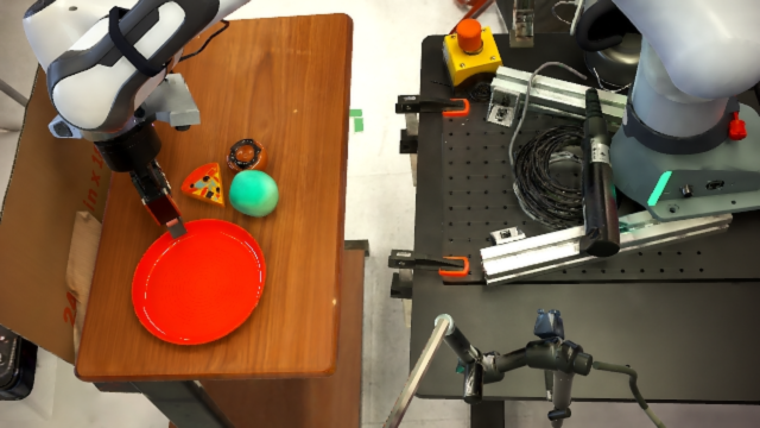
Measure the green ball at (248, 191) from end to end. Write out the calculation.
True size ≈ 6.8 cm
Edges: (230, 187), (279, 199)
Size in the image = √((279 − 230)² + (199 − 187)²) = 50 px
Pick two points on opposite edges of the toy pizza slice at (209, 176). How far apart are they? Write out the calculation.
True size ≈ 5.9 cm
Edges: (201, 200), (214, 163)
Size in the image = √((214 − 201)² + (200 − 163)²) = 39 px
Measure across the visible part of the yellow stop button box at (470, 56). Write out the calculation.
True size ≈ 10.0 cm
Edges: (459, 22), (479, 83)
Size in the image = √((479 − 459)² + (83 − 22)²) = 64 px
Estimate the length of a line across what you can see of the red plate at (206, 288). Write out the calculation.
True size ≈ 18.5 cm
Edges: (136, 313), (261, 250)
Size in the image = √((261 − 136)² + (313 − 250)²) = 140 px
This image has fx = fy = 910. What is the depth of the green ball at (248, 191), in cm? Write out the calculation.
Depth = focal length × true size ÷ size in the image = 910 × 6.8 ÷ 50 = 123.8 cm
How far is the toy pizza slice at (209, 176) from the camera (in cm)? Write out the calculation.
Depth = focal length × true size ÷ size in the image = 910 × 5.9 ÷ 39 = 137.7 cm
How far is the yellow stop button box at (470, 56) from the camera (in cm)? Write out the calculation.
Depth = focal length × true size ÷ size in the image = 910 × 10.0 ÷ 64 = 142.2 cm
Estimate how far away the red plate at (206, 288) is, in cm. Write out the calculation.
Depth = focal length × true size ÷ size in the image = 910 × 18.5 ÷ 140 = 120.2 cm
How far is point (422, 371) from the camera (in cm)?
82.4
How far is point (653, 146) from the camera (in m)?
1.114
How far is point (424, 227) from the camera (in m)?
1.293
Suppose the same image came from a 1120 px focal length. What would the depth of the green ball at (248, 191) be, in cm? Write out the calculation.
Depth = focal length × true size ÷ size in the image = 1120 × 6.8 ÷ 50 = 152.3 cm
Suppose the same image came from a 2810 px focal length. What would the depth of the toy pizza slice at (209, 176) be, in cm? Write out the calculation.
Depth = focal length × true size ÷ size in the image = 2810 × 5.9 ÷ 39 = 425.1 cm
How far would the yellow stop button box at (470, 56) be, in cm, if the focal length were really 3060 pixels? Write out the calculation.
Depth = focal length × true size ÷ size in the image = 3060 × 10.0 ÷ 64 = 478.1 cm
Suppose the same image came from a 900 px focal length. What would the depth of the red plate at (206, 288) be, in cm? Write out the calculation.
Depth = focal length × true size ÷ size in the image = 900 × 18.5 ÷ 140 = 118.9 cm
